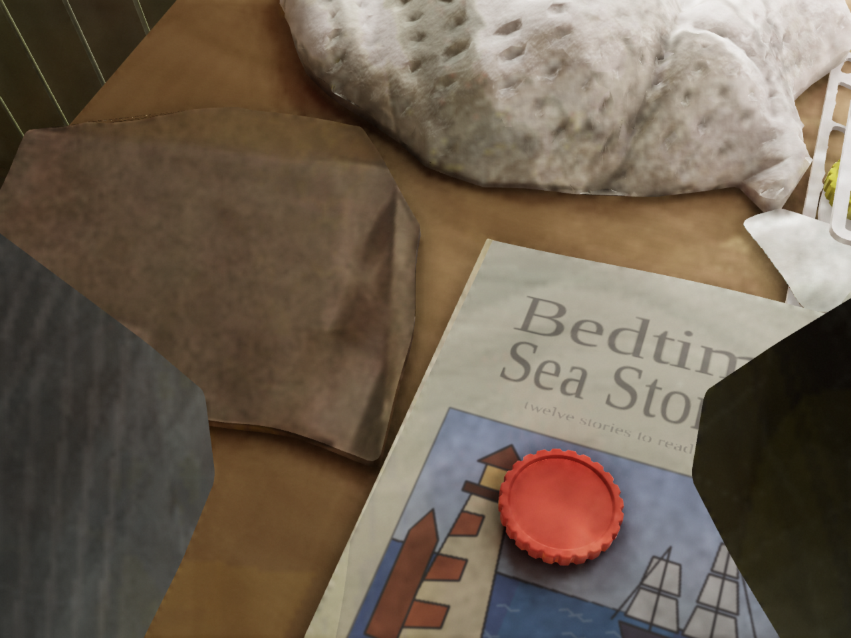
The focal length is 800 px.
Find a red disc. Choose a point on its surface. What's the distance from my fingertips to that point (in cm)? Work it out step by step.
Where the fingertips would meet: at (453, 431), depth ≈ 8.9 cm
Red disc: at (562, 510), depth ≈ 21.7 cm
Forward = object depth − fingertip depth = 21.7 − 8.9 = 12.8 cm
Right of the fingertips ≈ 3.4 cm
Down from the fingertips ≈ 4.0 cm
Distance = √(forward² + right² + down²) = √(12.8² + 3.4² + 4.0²) = 13.8 cm
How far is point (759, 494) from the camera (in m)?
0.073
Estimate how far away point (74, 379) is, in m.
0.056
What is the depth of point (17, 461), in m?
0.049
